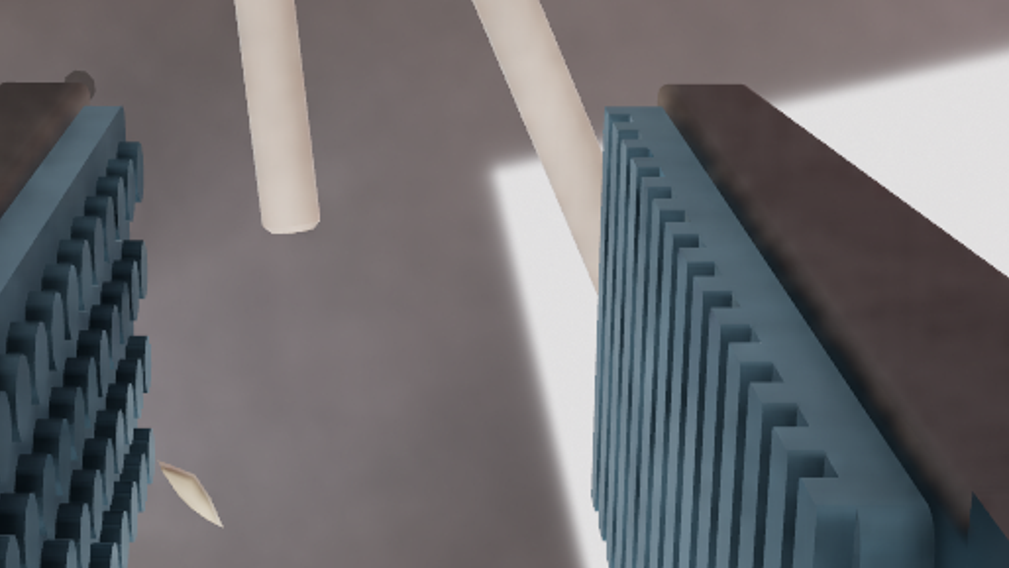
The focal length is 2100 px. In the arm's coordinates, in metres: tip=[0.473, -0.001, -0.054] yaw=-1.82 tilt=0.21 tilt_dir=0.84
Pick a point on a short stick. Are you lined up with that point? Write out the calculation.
Short stick: at (554, 146)
Where the gripper would land: (485, 214)
Error right in the image: about 0.006 m
Error up in the image: about 0.006 m
Image right, in the arm's axes = (cos(yaw), sin(yaw)) = (cos(-1.82), sin(-1.82)) = (-0.247, -0.969)
Image up, in the arm's axes = (-sin(yaw), cos(yaw)) = (0.969, -0.247)
Move = error right * image right + error up * image up = 0.006 * (-0.247, -0.969) + 0.006 * (0.969, -0.247) = (0.004, -0.007) m
Goal = tip + move = (0.473, -0.001) + (0.004, -0.007) = (0.477, -0.008) m
Length of the move = sqrt(0.004^2 + (-0.007)^2) = 0.008 m
Lined up (within 0.02 m)? 0.008 < 0.02, so yes
